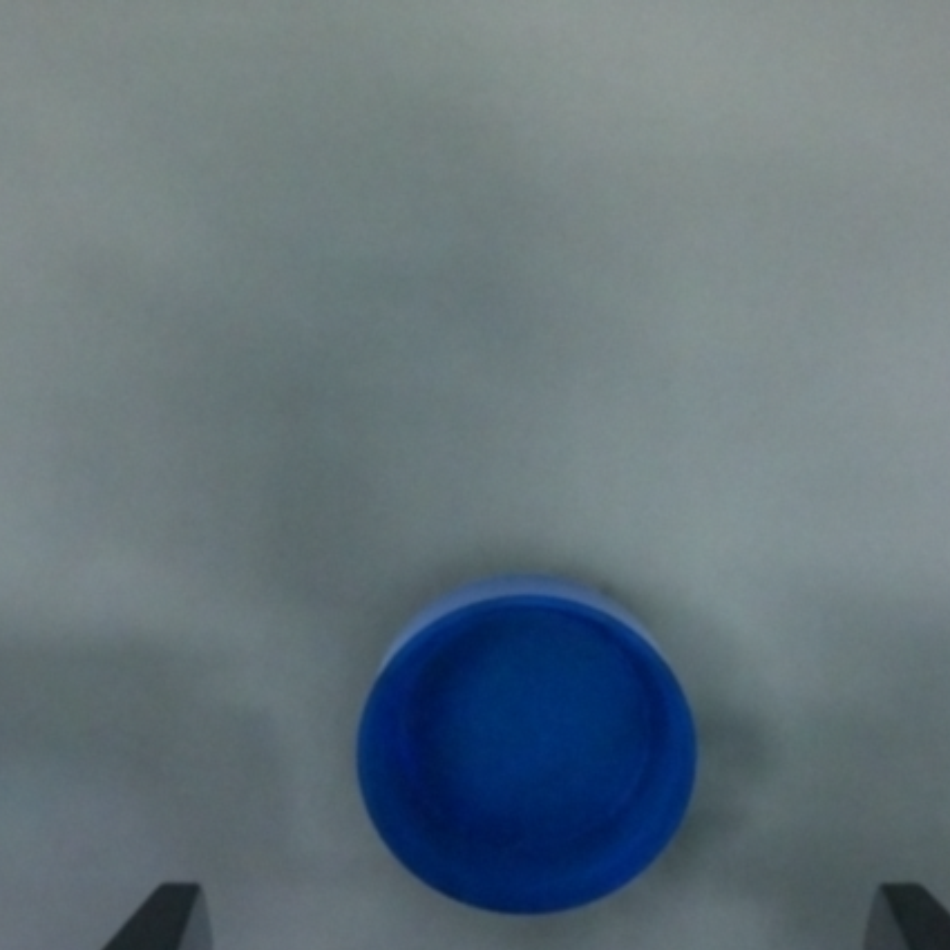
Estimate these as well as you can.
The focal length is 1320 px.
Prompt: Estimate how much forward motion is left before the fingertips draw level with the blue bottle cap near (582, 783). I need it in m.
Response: 0.03 m more.

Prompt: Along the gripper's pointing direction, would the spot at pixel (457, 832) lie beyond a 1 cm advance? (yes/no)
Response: Yes.

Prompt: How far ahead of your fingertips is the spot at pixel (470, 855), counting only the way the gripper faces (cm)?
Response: The spot at pixel (470, 855) is 3 cm ahead.

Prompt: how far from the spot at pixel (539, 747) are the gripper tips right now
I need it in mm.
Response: The fingertips are 34 mm from the spot at pixel (539, 747).

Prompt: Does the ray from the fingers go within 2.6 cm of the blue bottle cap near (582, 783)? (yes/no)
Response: Yes.

